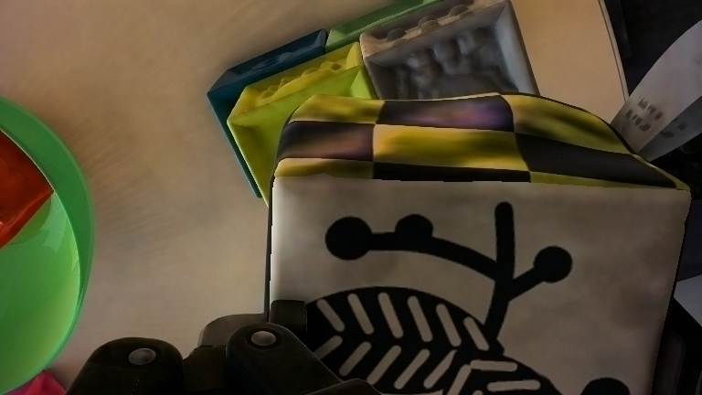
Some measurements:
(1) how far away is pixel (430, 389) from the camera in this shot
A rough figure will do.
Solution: It's roughly 14 cm from the lens.
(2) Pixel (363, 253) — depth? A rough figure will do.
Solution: 13 cm or so.
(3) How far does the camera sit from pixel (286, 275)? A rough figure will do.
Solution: Depth: 14 cm.
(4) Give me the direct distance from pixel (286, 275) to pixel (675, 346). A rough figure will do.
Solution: approx 7 cm
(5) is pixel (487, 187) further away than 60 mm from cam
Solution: Yes
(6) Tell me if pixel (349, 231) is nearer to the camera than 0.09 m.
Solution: No
